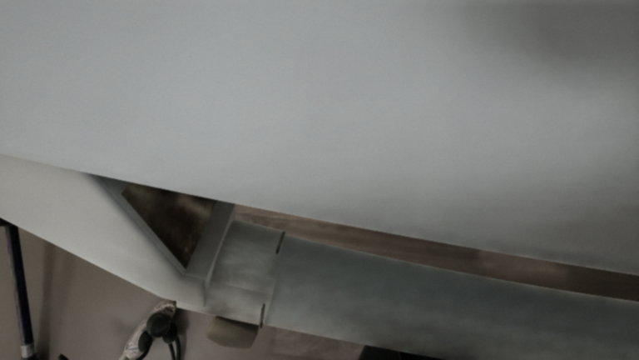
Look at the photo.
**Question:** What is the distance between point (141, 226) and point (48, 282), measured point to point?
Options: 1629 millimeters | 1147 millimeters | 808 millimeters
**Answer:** 808 millimeters

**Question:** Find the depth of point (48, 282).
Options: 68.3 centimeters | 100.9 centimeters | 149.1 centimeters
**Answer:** 68.3 centimeters

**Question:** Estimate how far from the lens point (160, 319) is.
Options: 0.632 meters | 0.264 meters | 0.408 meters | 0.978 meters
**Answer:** 0.632 meters

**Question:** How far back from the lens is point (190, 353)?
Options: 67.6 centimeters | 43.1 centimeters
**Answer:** 67.6 centimeters

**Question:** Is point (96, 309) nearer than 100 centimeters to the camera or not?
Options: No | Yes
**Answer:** Yes

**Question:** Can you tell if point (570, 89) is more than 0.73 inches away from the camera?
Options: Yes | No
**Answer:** Yes

